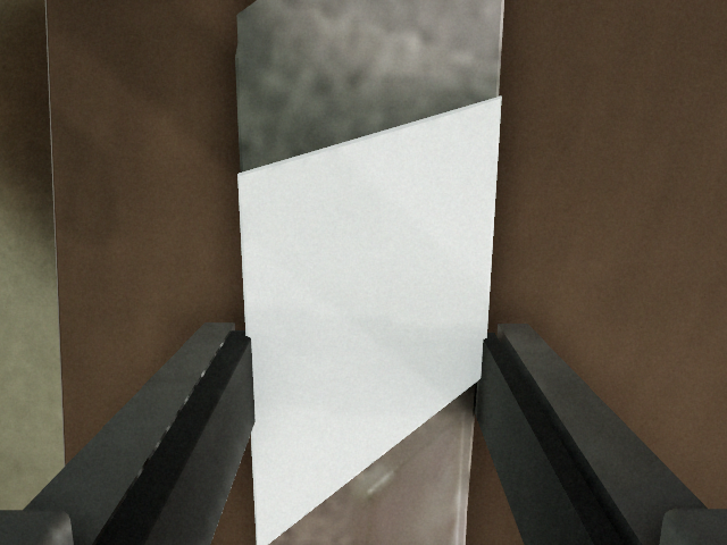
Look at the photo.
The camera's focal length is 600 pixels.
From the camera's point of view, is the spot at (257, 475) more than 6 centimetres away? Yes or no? Yes.
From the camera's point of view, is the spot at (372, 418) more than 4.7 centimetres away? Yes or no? Yes.
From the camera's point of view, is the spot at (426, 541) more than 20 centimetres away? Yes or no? No.
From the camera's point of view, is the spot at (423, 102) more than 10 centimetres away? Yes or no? No.
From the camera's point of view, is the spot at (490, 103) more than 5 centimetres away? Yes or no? Yes.
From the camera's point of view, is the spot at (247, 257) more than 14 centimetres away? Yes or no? No.
